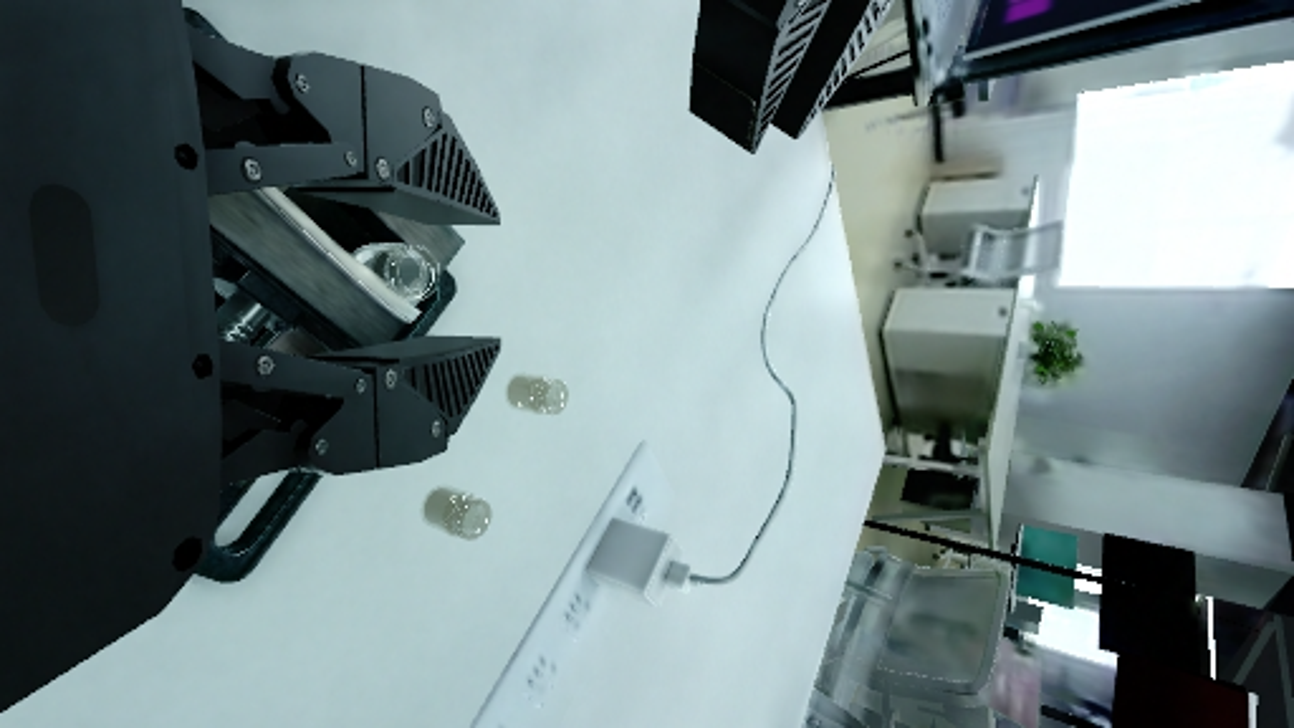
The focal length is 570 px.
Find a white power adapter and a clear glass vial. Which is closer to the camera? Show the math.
White power adapter: pixel (643, 552), depth ≈ 36.4 cm
Clear glass vial: pixel (387, 259), depth ≈ 19.7 cm
Depths: 19.7 < 36.4
Closer to the camera: clear glass vial
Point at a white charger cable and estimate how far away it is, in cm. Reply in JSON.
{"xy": [678, 572], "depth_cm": 35.4}
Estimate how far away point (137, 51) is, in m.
0.060
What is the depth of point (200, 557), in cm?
6.9
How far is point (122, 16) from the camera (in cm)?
5.8
